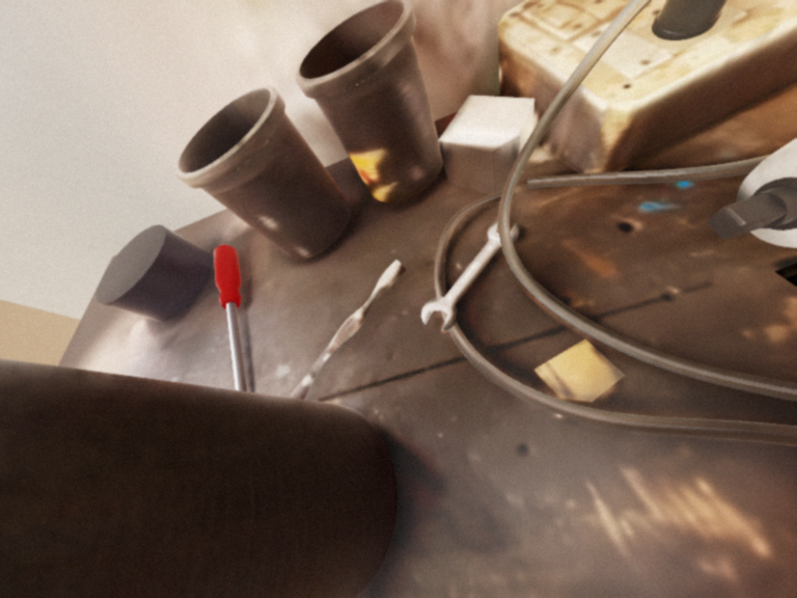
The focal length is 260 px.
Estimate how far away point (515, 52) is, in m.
0.205
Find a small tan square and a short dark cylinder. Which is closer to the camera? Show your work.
Small tan square: pixel (588, 369), depth ≈ 14.7 cm
Short dark cylinder: pixel (153, 279), depth ≈ 29.8 cm
Depths: 14.7 < 29.8
Closer to the camera: small tan square
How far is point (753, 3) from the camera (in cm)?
14.7
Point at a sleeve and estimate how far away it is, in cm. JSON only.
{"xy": [249, 166], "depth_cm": 19.8}
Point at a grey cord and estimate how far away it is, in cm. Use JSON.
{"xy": [704, 372], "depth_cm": 12.6}
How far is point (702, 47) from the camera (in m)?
0.149
